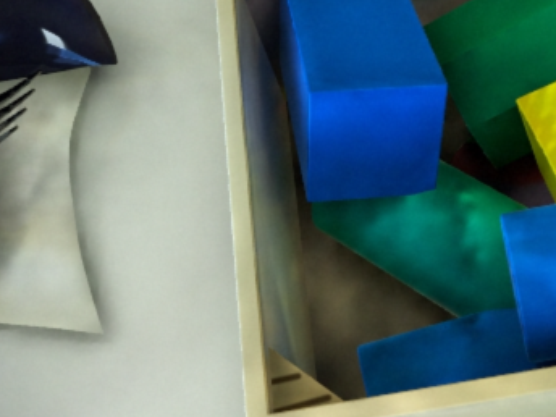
How far is the blue block at (353, 70) away from the long handled utensil at (15, 21), in millimeters? Digits only.
Answer: 137
Out of the long handled utensil at (15, 21) and the blue block at (353, 70), which is closer in?
Answer: blue block
what depth is point (480, 115) at
I need it in millimeters. Digits only.
Answer: 220
Is point (50, 186) less than 210 mm from the camera?
Answer: No
Tell me the distance from the viewpoint to point (131, 25). I need it in millimeters. Digits only.
Answer: 307
What's farther from the viewpoint: point (466, 324) or point (52, 157)?
Answer: point (52, 157)
Point (288, 256) and point (480, 115): distance, in millimeters? Digits only.
Answer: 55
